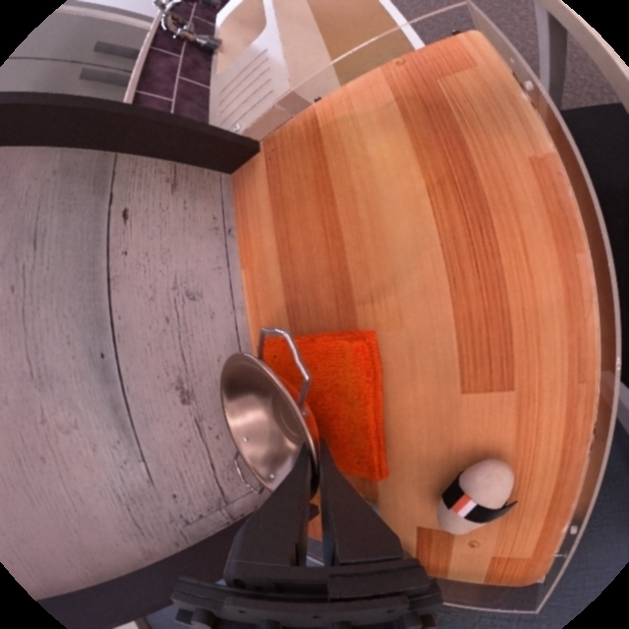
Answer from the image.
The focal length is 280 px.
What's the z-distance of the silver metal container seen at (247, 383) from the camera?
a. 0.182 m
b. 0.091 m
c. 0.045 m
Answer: a
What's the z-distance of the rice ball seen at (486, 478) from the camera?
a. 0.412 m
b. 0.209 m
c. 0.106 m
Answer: c
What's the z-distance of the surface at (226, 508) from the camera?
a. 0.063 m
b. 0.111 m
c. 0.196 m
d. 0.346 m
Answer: c
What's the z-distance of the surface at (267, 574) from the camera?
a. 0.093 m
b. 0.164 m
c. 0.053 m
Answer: c
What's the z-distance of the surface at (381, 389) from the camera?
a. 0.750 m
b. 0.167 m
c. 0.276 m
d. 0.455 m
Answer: b
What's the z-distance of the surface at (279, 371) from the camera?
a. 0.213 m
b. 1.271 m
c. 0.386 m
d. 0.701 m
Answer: a
